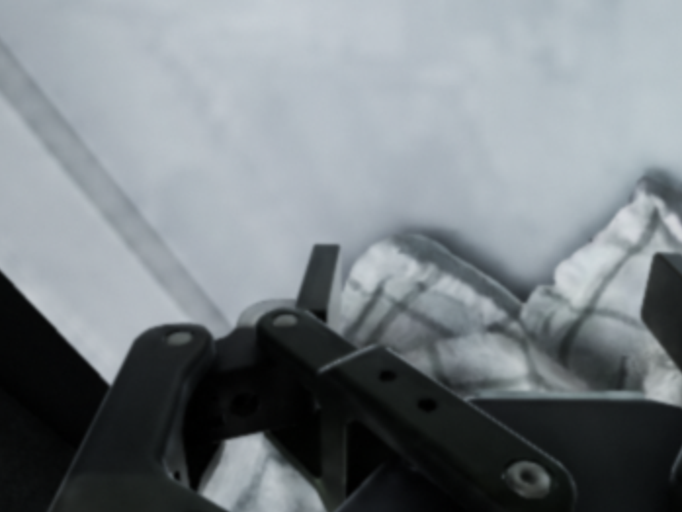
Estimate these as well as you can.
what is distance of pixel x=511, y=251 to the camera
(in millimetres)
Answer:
231 millimetres
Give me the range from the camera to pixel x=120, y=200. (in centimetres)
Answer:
22.4 centimetres
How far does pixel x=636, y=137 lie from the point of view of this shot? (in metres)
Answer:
0.205 metres
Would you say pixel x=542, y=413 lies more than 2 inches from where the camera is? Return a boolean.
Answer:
true
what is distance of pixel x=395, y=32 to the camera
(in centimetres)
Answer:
19.8 centimetres
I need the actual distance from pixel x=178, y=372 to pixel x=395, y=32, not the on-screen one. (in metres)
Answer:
0.145 metres
